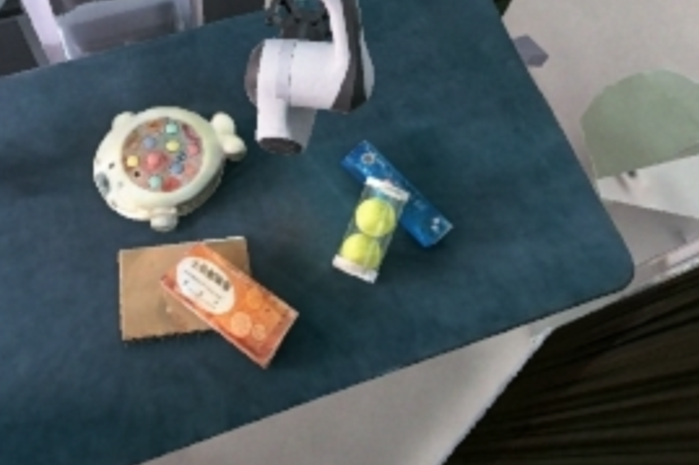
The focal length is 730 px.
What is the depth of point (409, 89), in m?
1.375
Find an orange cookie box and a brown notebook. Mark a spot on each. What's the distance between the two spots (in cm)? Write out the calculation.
Orange cookie box: at (266, 328), depth ≈ 111.6 cm
Brown notebook: at (141, 297), depth ≈ 117.2 cm
Difference in the image plane ≈ 20.4 cm
Depth difference = 117.2 − 111.6 = 5.6 cm
Distance = √(difference in the image plane² + depth difference²) = √(20.4² + 5.6²) = 21.2 cm
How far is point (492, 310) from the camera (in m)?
1.205
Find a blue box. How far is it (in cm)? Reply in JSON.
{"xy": [370, 164], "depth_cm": 125.5}
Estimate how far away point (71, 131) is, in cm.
129.9
